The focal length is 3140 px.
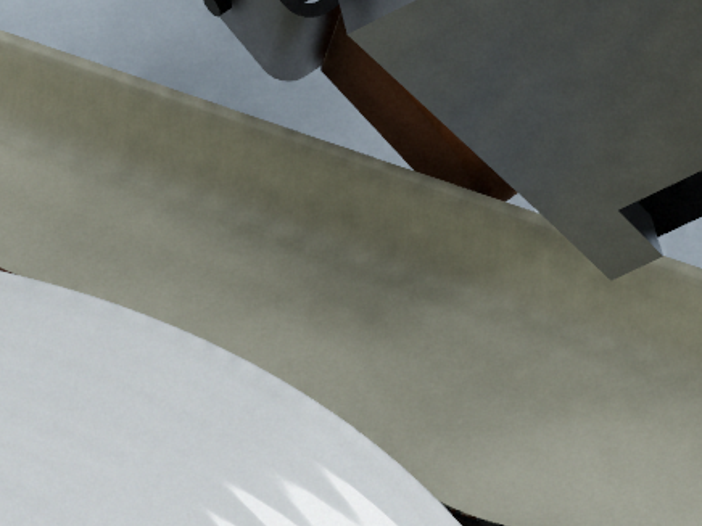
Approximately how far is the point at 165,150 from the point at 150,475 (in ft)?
0.354

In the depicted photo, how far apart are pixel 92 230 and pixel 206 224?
1.5 cm

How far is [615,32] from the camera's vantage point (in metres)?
0.306

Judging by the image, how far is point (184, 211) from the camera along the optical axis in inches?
16.27

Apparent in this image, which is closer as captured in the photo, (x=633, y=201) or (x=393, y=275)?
(x=633, y=201)

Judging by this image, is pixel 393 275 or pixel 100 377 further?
pixel 393 275

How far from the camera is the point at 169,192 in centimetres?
41.6

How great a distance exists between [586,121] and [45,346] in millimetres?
61

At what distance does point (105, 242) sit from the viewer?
40.9 cm

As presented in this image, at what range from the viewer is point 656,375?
0.381 metres

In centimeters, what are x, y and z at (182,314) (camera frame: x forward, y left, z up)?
(39.6, 2.1, -0.6)

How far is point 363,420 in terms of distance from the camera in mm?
377

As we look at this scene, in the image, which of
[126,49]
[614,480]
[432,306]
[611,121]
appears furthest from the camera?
[126,49]

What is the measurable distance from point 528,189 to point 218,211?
0.304ft

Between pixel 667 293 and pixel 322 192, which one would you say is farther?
pixel 322 192

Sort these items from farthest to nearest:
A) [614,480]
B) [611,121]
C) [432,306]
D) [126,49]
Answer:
[126,49] → [432,306] → [614,480] → [611,121]

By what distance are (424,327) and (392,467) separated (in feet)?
0.281

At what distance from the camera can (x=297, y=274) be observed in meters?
0.402

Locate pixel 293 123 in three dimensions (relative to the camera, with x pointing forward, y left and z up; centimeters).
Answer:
(49.9, 0.9, 2.2)

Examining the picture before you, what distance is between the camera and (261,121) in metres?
0.408

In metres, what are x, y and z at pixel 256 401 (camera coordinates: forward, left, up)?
(0.318, 0.010, -0.014)

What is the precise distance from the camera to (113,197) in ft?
1.368
